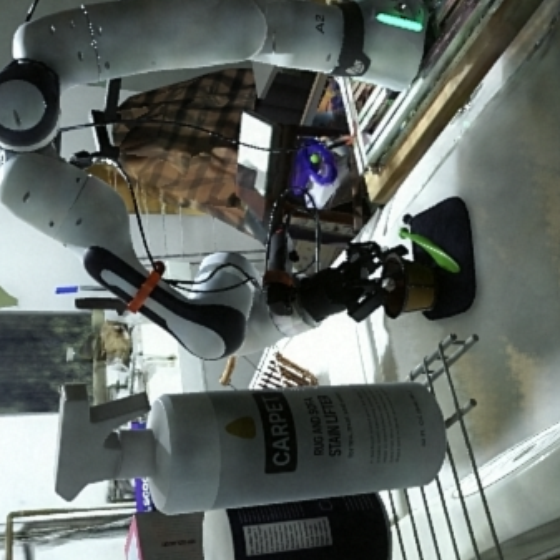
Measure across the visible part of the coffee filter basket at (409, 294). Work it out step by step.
Real size ≈ 7.8 cm
Endpoints: (408, 259), (411, 313)
Size in the image = √((411 − 408)² + (313 − 259)²) = 54 px
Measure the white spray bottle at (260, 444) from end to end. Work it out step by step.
Real size ≈ 20.7 cm
Endpoints: (156, 455), (445, 426)
Size in the image = √((445 − 156)² + (455 − 426)²) = 290 px
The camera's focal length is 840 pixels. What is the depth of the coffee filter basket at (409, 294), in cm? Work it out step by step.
Depth = focal length × real size / size in the image = 840 × 7.8 / 54 = 121.3 cm
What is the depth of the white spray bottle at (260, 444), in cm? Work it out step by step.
Depth = focal length × real size / size in the image = 840 × 20.7 / 290 = 60.0 cm
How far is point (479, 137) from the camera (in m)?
1.150
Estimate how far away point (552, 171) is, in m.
1.000
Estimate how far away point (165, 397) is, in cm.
55.7
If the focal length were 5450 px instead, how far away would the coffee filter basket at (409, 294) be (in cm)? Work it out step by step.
Depth = focal length × real size / size in the image = 5450 × 7.8 / 54 = 787.2 cm
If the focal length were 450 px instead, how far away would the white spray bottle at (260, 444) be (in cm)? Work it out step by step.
Depth = focal length × real size / size in the image = 450 × 20.7 / 290 = 32.1 cm
